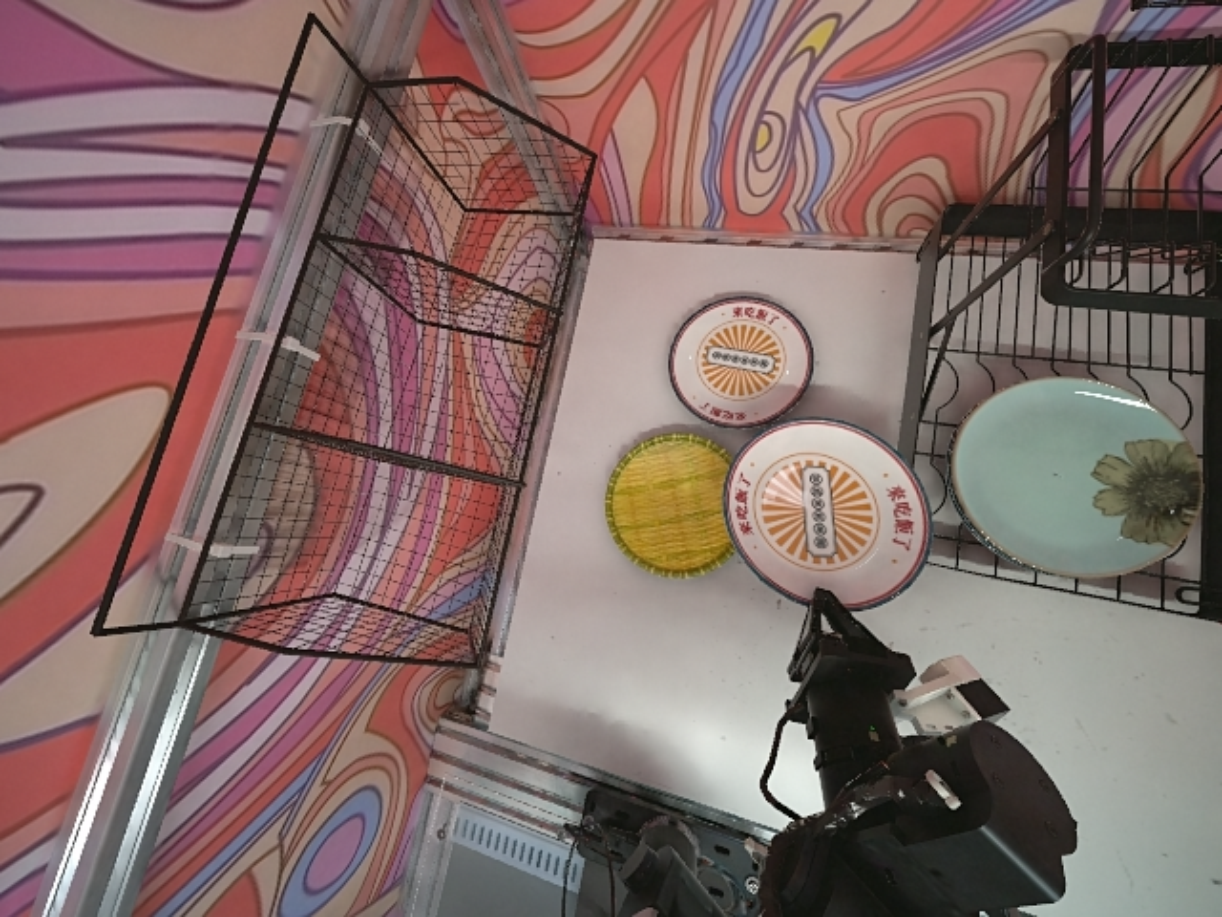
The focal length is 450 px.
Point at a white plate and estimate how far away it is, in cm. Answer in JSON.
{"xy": [793, 488], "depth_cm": 47.8}
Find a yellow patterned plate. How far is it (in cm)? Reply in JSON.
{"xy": [669, 533], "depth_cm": 56.5}
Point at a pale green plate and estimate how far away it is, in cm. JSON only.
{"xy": [1039, 451], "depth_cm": 46.4}
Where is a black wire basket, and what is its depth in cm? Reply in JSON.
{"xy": [209, 310], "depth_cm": 23.0}
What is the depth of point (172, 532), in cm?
25.9
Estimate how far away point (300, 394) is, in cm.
29.4
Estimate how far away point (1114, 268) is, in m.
0.526
